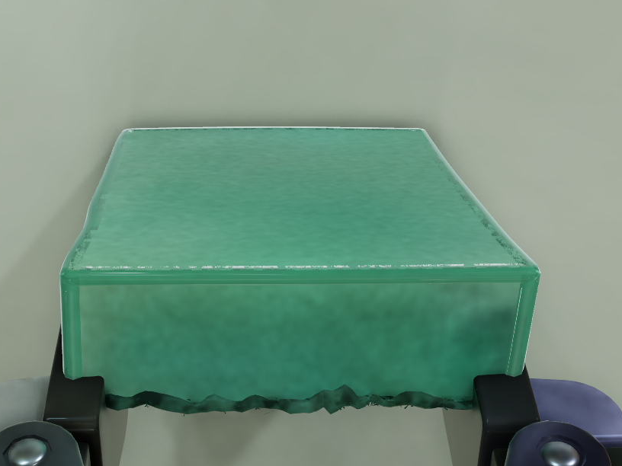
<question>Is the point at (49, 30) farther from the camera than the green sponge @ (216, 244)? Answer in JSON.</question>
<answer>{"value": true}</answer>
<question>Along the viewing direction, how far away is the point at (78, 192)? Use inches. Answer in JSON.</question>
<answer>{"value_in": 8.3}</answer>
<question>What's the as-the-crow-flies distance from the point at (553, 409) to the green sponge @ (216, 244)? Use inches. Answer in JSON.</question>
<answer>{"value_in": 1.9}</answer>
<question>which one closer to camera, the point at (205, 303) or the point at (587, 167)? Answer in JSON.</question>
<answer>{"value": "point at (205, 303)"}</answer>
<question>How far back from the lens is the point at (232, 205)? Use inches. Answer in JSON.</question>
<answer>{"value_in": 6.3}</answer>
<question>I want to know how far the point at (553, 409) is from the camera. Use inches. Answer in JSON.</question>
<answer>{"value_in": 5.5}</answer>
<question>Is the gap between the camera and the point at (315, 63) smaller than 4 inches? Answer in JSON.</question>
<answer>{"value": false}</answer>
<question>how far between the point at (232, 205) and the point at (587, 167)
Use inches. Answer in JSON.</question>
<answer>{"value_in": 3.4}</answer>
